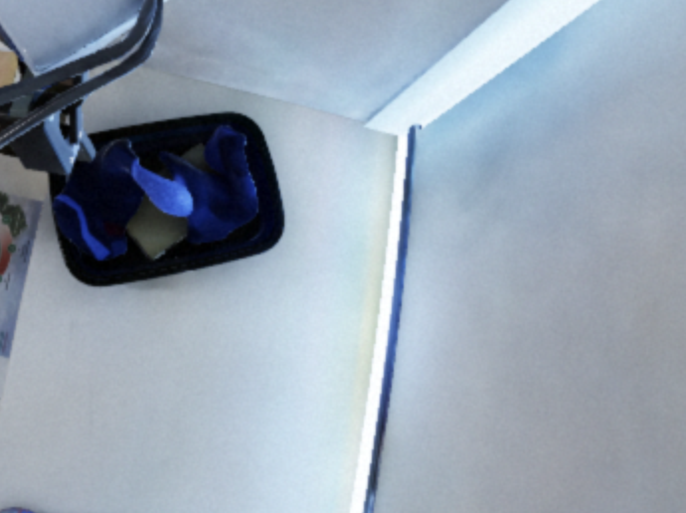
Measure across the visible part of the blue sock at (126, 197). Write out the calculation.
Real size ≈ 18.9 cm
Opposite edges: (54, 210), (250, 175)
Size in the image = √((250 - 54)² + (210 - 175)²) = 199 px
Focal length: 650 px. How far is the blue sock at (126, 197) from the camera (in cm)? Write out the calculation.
Depth = focal length · real size / size in the image = 650 · 18.9 / 199 = 61.7 cm
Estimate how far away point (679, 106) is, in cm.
33.0
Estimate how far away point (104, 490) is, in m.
0.570
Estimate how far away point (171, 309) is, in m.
0.635
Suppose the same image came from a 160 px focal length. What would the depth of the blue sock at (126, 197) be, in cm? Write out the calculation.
Depth = focal length · real size / size in the image = 160 · 18.9 / 199 = 15.2 cm
